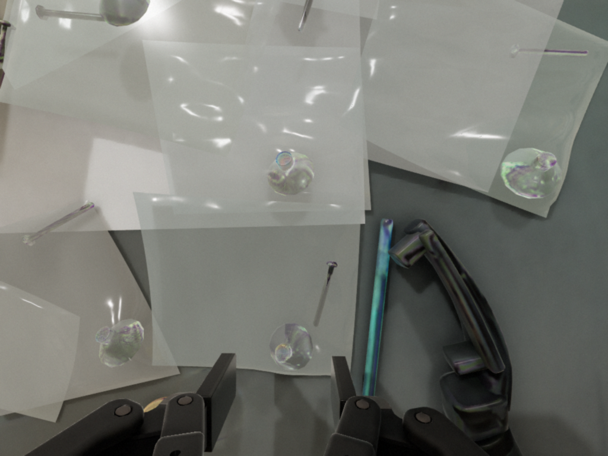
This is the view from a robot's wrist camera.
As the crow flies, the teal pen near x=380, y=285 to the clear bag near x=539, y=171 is 10.3 centimetres.
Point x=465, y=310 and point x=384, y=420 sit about 7.4 centimetres from each other.
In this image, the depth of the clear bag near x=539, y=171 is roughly 16.1 centimetres.
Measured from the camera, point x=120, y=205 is 18.8 centimetres away.
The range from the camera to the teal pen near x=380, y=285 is 18.0 centimetres.
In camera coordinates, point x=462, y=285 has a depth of 15.0 centimetres.
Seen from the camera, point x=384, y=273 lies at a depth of 18.0 centimetres.
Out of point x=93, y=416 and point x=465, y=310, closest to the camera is point x=93, y=416.
